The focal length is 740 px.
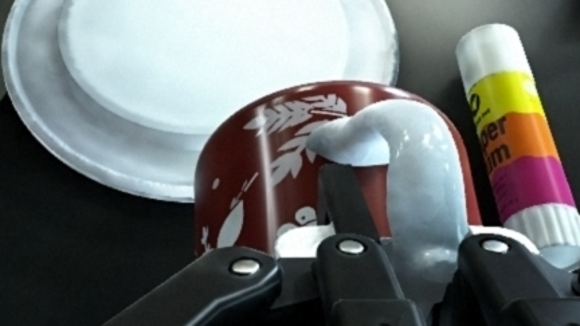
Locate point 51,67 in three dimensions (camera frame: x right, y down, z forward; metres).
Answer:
(-0.113, -0.045, 0.346)

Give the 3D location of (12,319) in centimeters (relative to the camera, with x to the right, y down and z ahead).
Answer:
(-10.6, 6.0, 28.0)

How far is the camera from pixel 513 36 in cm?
34.8

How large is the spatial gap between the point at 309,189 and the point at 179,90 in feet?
0.508

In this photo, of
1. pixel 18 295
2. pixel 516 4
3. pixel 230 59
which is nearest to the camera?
pixel 18 295

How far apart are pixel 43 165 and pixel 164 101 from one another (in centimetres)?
6.0

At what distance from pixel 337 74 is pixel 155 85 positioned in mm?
86

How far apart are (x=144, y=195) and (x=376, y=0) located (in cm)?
16.3

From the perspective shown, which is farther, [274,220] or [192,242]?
[192,242]

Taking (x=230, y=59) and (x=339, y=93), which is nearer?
(x=339, y=93)

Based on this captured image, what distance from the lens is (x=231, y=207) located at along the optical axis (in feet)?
0.670

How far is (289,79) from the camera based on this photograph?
0.341 meters

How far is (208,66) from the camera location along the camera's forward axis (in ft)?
1.122

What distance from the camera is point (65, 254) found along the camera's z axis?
297mm

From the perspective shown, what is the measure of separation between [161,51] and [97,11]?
4.1 cm

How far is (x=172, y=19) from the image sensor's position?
35.7cm

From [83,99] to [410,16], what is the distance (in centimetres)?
17.4

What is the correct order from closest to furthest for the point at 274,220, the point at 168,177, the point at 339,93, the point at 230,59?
the point at 274,220, the point at 339,93, the point at 168,177, the point at 230,59

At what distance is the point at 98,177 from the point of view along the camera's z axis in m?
0.313

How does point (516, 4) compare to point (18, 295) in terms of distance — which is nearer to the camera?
point (18, 295)

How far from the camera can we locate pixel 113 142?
0.325 metres

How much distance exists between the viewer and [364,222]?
142 mm

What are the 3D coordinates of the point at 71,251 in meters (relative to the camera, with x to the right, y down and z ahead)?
(-0.089, 0.036, 0.298)
